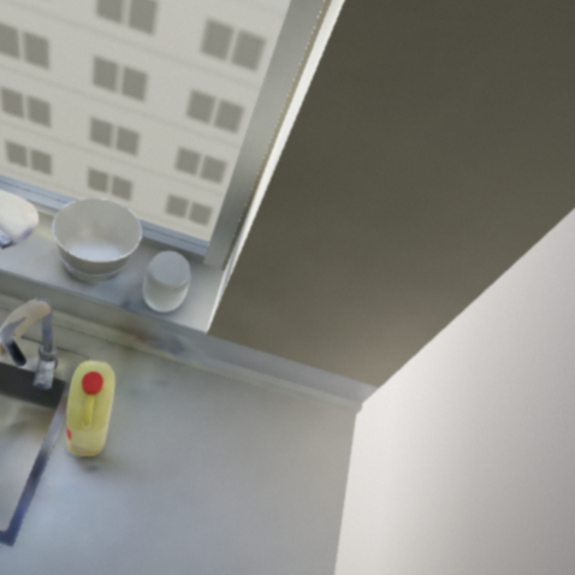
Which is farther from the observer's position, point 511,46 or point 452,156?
point 452,156

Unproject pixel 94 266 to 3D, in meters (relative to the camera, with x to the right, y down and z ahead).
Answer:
(-0.430, -0.047, 1.487)

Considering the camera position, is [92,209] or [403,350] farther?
[92,209]

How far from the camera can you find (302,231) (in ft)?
3.97

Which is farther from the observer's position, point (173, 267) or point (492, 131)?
point (173, 267)

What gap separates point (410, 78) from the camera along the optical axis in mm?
884

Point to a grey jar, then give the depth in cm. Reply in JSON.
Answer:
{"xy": [164, 266], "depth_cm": 151.9}

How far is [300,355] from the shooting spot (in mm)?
1621

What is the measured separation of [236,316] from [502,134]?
77.3 cm

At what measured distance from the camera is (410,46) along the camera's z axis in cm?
84.2

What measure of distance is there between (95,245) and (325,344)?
601 mm

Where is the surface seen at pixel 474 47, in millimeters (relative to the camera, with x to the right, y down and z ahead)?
(234, -300, 827)

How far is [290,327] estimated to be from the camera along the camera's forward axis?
59.69 inches

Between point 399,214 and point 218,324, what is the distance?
1.980 ft

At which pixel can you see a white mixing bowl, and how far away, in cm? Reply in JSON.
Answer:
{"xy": [99, 236], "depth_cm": 163.6}

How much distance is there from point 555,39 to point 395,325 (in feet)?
2.42

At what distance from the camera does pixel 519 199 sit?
1.04 m

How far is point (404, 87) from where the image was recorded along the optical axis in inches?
35.34

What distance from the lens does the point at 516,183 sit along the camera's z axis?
101.0 cm

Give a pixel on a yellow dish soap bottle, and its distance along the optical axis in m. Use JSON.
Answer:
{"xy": [86, 440], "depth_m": 1.459}
